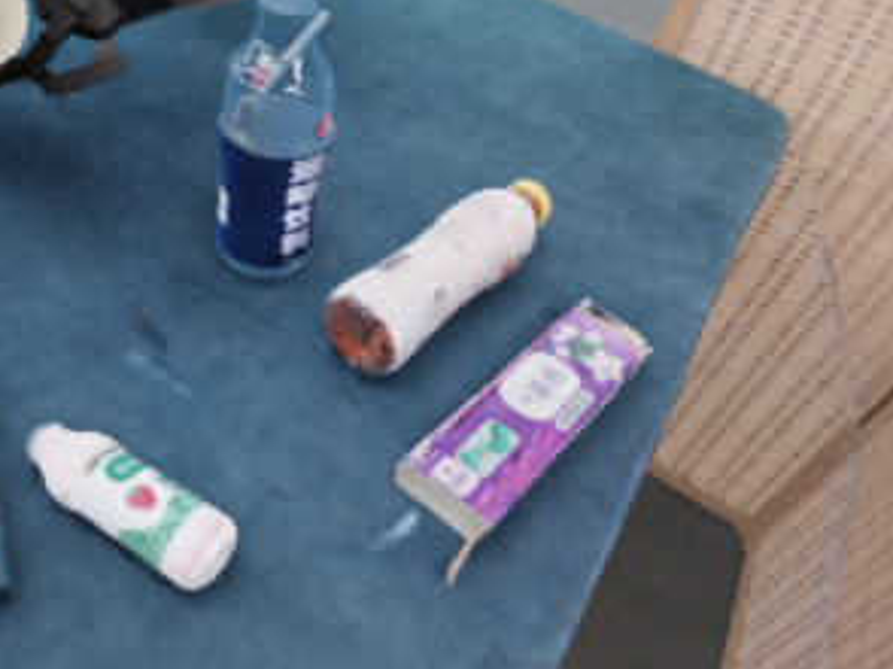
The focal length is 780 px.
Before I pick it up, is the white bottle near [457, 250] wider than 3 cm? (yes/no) yes
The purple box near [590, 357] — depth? 51.9 cm
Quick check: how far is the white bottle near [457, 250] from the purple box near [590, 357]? 11.4 cm
